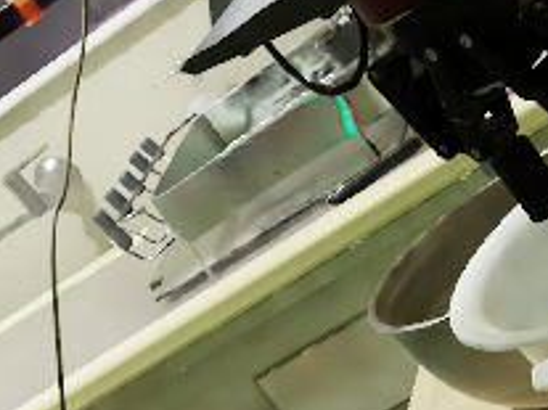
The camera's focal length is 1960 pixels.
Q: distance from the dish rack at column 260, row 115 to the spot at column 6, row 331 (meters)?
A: It comes to 0.53 m.
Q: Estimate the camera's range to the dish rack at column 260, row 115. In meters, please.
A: About 2.55 m from the camera.
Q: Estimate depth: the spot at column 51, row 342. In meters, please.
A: I'd estimate 2.55 m.
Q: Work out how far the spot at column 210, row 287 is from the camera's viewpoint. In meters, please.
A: The camera is 2.26 m from the spot at column 210, row 287.
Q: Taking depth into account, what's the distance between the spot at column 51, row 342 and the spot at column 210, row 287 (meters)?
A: About 0.37 m.
